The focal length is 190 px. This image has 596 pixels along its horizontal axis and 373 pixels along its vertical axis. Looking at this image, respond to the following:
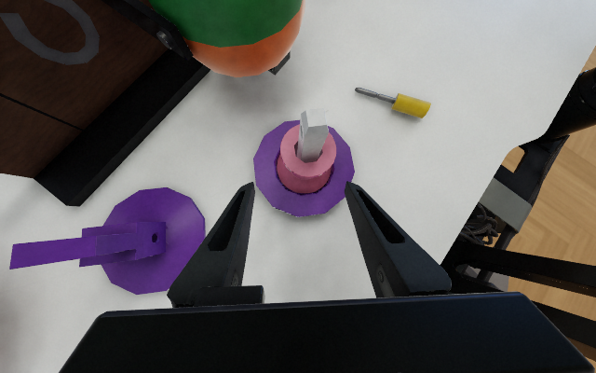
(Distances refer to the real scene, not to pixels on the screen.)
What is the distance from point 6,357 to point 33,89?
0.771 feet

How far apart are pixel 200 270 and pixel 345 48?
0.282 meters

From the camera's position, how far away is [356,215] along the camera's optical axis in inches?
4.14

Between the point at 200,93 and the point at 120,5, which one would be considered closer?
the point at 120,5

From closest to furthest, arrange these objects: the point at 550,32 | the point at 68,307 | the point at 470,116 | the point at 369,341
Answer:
the point at 369,341
the point at 68,307
the point at 470,116
the point at 550,32

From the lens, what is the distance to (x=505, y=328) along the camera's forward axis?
0.042 metres

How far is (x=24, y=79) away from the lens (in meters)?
0.144

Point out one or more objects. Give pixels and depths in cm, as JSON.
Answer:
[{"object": "cover", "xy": [146, 261], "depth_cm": 17.1}, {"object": "pin", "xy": [399, 102], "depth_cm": 21.0}]

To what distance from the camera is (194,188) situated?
20.0cm

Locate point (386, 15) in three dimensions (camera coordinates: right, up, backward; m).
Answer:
(0.117, 0.227, -0.250)

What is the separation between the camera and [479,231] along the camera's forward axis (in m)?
0.301

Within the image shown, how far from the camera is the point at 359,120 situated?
8.71 inches

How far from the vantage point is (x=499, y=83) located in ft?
0.778

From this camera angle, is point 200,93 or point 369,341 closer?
point 369,341

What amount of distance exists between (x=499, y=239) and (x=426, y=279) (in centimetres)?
40.6

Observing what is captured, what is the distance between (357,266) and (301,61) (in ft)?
0.807

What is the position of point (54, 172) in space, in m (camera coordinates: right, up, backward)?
(-0.239, 0.013, -0.185)

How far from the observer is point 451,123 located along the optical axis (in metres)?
0.225
